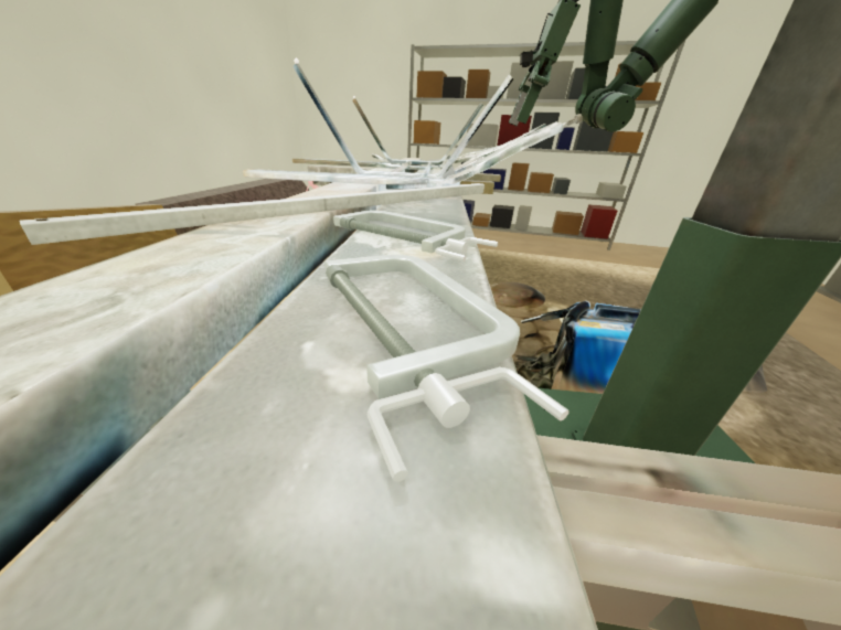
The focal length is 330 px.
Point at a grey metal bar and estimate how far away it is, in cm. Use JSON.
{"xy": [193, 216], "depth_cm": 26.0}
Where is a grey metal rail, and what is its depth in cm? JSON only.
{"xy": [355, 179], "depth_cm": 56.1}
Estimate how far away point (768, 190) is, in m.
0.427
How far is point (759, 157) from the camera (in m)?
0.440
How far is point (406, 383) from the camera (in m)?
0.096
